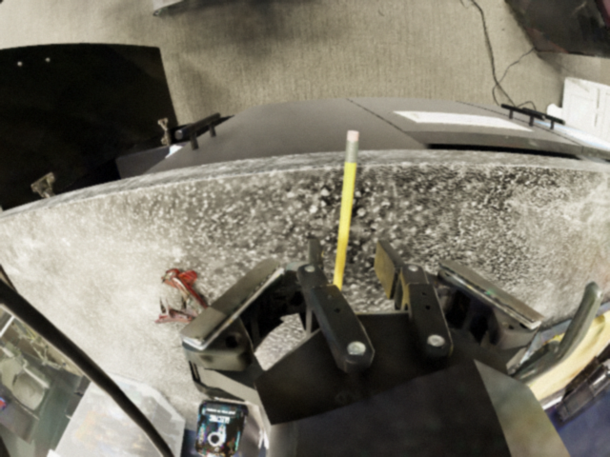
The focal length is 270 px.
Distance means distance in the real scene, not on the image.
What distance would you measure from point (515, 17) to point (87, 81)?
5.005ft

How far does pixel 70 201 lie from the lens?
0.184 meters

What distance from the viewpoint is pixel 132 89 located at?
0.589 meters

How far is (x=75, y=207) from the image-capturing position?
186 mm

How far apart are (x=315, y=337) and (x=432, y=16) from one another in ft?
3.761

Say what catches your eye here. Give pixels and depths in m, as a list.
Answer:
- cabinet door (413,118): 0.404 m
- pencil (350,184): 0.169 m

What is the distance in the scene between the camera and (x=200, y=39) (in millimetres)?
784

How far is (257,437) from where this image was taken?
1.316ft

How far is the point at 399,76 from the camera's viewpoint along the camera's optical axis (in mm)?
856

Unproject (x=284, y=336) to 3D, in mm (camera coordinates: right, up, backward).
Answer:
(-21, -112, -264)

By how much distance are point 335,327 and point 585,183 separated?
296 millimetres

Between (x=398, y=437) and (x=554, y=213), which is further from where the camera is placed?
(x=554, y=213)

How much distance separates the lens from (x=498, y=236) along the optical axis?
0.648ft

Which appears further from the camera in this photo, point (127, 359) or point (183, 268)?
point (127, 359)

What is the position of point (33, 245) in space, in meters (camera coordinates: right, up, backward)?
(-0.333, -0.021, -0.212)

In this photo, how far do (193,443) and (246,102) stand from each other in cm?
110.3

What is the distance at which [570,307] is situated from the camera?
0.267 m

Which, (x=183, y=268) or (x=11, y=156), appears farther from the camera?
(x=11, y=156)
